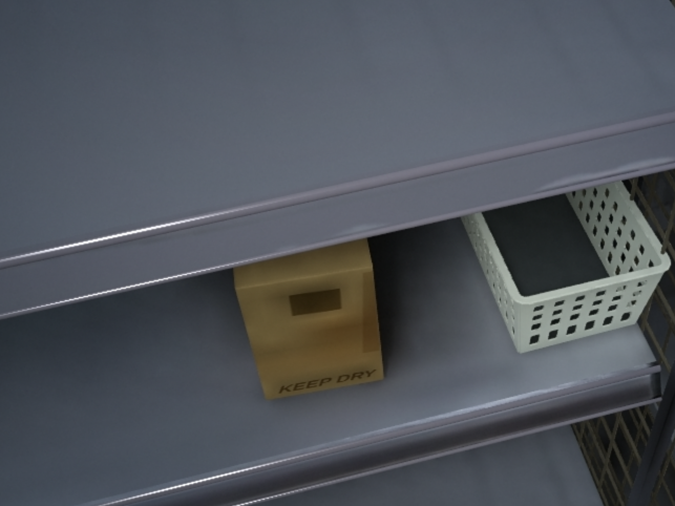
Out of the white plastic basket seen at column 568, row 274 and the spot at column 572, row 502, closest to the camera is the white plastic basket seen at column 568, row 274.
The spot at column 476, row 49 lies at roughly 58.7 centimeters from the camera.
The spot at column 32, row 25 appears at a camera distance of 64.2 centimeters.
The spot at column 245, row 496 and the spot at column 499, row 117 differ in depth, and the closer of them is the spot at column 499, row 117.
